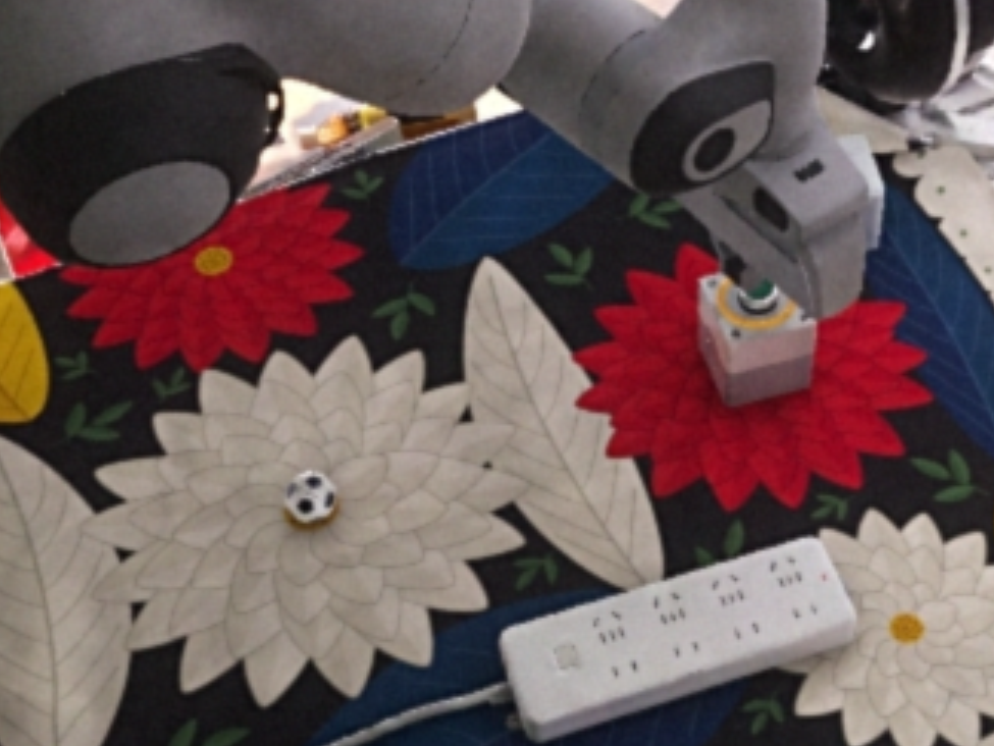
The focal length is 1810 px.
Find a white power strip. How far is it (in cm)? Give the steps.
Position in the image: (686, 640)
Edges: (488, 697), (847, 581)
Size in pixels = sqrt((847 - 488)^2 + (697 - 581)^2) = 377 px
Actual size: about 24.6 cm
Distance from the camera = focal length * actual size / size in pixels = 1810 * 24.6 / 377 = 118.1 cm
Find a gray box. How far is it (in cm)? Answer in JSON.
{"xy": [735, 350], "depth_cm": 130.7}
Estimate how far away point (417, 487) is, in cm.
129.2
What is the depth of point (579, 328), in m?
1.407
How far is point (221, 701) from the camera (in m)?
1.165
